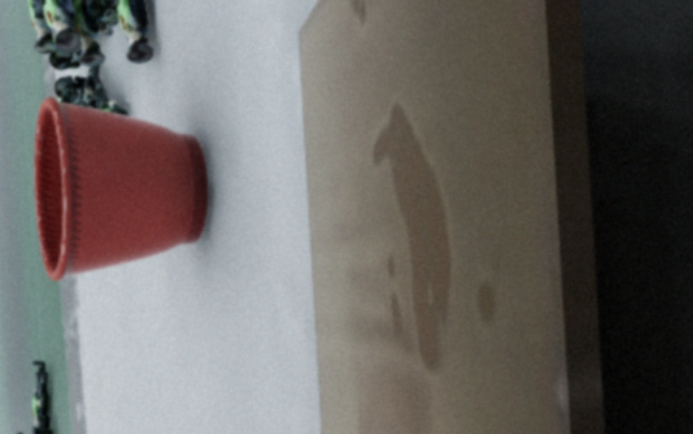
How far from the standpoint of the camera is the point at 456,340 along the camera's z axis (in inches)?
3.91

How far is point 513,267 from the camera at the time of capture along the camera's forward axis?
0.085 metres

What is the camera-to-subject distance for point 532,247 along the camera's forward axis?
0.265ft

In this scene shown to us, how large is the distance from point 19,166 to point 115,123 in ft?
1.103

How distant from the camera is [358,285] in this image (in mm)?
139

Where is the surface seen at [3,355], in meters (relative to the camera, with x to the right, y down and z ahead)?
(-0.208, 0.084, 0.633)

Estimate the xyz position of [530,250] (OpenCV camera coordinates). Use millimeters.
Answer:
(14, 3, 81)

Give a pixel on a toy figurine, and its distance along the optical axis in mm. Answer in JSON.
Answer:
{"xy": [82, 6], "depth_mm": 280}

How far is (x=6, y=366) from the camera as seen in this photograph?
2.037ft

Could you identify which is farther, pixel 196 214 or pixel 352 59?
pixel 196 214

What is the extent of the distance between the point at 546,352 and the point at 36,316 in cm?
45.7

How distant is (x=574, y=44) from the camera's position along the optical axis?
3.07 inches

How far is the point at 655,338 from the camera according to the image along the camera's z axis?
0.102 metres

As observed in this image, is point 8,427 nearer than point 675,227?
No

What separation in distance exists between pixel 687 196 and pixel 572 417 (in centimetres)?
3.2

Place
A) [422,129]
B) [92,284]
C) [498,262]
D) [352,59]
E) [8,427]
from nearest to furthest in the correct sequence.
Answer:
1. [498,262]
2. [422,129]
3. [352,59]
4. [92,284]
5. [8,427]

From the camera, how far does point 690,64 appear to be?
0.098 metres

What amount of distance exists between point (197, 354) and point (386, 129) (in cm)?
13.2
